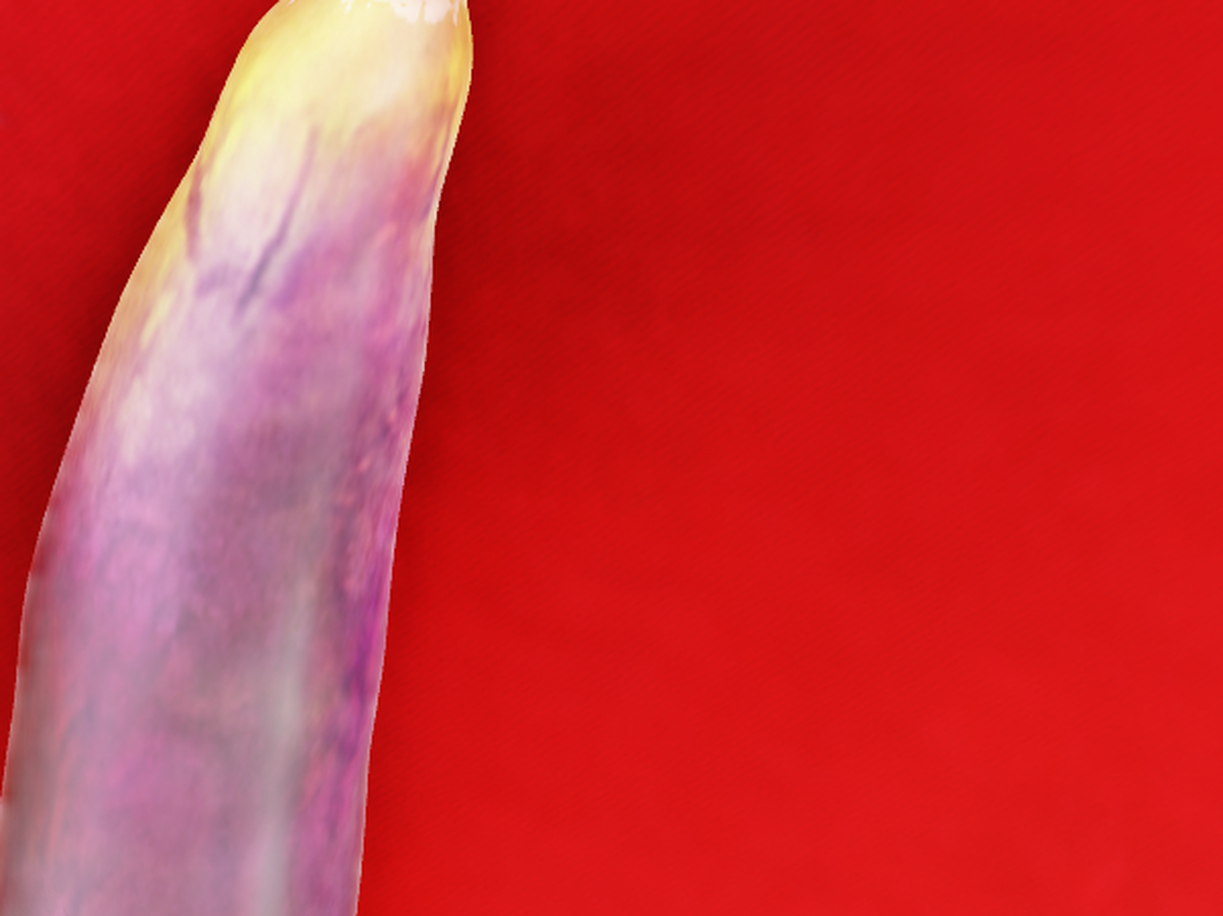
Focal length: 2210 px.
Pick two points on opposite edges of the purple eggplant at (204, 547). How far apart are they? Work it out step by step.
Actual span ~ 3.8 cm
Edge pixels: (41, 526), (391, 573)
Apparent span = sqrt((391 - 41)**2 + (573 - 526)**2) = 353 px
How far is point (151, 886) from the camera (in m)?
0.242
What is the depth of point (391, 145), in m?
0.207
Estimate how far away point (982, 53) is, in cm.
23.5
